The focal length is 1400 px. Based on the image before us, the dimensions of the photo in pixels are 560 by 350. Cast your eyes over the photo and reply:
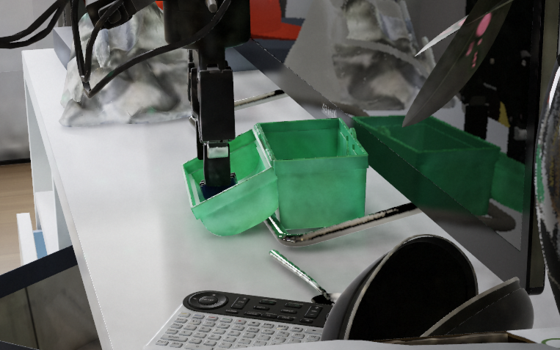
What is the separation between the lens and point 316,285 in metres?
1.022

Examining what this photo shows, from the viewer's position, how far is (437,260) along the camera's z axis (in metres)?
0.921

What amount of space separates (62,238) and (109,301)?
0.509 m

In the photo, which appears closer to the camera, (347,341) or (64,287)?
(347,341)

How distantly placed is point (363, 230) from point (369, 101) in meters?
0.121

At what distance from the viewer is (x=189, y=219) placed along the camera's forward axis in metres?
1.217

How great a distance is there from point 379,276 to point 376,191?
0.394m

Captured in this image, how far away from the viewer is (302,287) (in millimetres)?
1043

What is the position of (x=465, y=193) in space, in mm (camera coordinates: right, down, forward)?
(134, 13, 1005)

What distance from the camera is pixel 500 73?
0.928m

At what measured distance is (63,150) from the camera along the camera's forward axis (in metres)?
1.466

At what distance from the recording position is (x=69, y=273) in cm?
146.5

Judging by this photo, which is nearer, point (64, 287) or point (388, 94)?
point (388, 94)

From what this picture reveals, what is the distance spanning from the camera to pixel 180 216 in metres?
1.224

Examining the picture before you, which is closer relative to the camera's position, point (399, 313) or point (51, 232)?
point (399, 313)

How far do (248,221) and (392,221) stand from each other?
0.400 ft

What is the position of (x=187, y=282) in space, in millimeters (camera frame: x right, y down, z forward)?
(-70, 82, 1060)

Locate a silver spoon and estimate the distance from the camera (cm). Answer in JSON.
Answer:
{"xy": [277, 257], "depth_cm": 109.3}
